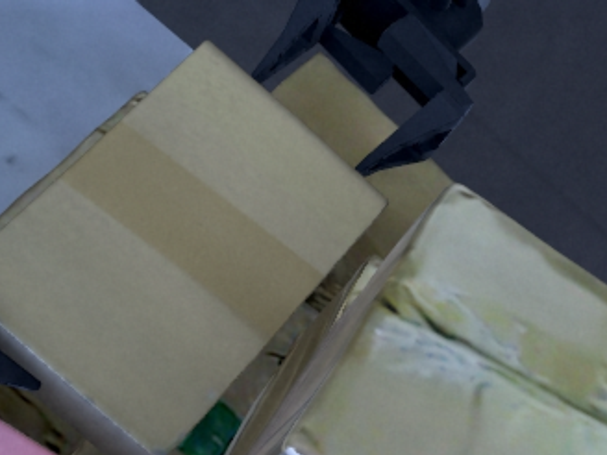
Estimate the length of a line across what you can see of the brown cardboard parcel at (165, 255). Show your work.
True span ≈ 13.9 cm
Opposite edges: (66, 168), (266, 345)
Apparent span = √((266 - 66)² + (345 - 168)²) = 267 px
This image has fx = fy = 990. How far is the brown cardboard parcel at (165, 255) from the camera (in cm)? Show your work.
Depth = focal length × true span / apparent span = 990 × 13.9 / 267 = 51.5 cm
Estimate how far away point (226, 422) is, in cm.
63.1
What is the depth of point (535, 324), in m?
0.364
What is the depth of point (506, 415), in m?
0.347
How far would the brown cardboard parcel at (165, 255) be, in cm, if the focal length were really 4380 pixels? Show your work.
Depth = focal length × true span / apparent span = 4380 × 13.9 / 267 = 228.0 cm
